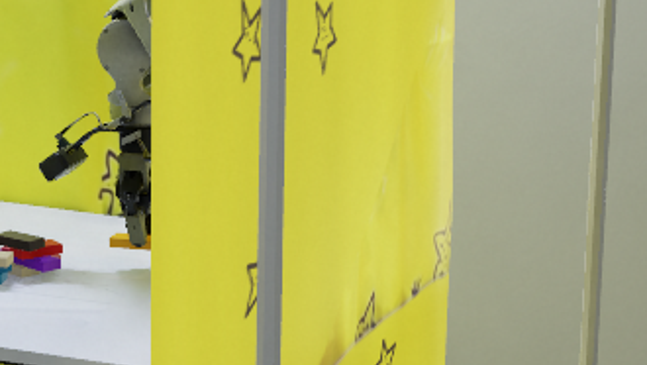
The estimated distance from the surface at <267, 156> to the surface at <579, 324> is 1.7 meters.
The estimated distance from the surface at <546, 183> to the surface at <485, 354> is 0.3 meters.
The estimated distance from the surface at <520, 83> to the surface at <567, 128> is 0.1 meters.
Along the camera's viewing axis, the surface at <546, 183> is 3.6 meters out.
